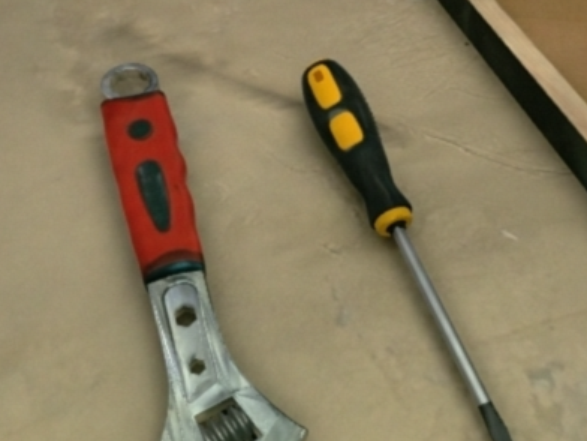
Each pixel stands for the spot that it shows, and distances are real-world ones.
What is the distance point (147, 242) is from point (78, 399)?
6.5cm

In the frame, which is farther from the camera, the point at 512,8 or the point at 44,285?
the point at 512,8

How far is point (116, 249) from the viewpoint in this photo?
0.26 metres

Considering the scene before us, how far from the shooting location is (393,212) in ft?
0.82

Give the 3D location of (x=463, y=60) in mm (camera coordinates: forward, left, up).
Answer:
(341, -100, 94)

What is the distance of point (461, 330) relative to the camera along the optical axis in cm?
23.8

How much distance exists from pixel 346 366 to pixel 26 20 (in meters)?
0.28

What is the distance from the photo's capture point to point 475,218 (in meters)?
0.27

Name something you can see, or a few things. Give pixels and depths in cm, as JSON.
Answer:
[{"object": "red handled adjustable wrench", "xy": [162, 239], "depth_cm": 23.7}]

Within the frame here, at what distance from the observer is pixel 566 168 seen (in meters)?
0.29

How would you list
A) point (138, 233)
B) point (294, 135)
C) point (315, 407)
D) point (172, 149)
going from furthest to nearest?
1. point (294, 135)
2. point (172, 149)
3. point (138, 233)
4. point (315, 407)

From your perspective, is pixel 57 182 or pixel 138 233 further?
pixel 57 182

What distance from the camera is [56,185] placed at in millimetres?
277

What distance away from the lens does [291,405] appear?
218 mm

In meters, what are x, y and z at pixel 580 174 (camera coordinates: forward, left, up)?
(0.284, -0.141, 0.022)

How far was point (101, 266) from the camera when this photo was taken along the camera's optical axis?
25.1cm

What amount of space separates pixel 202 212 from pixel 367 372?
0.10m

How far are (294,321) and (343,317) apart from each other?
21 millimetres
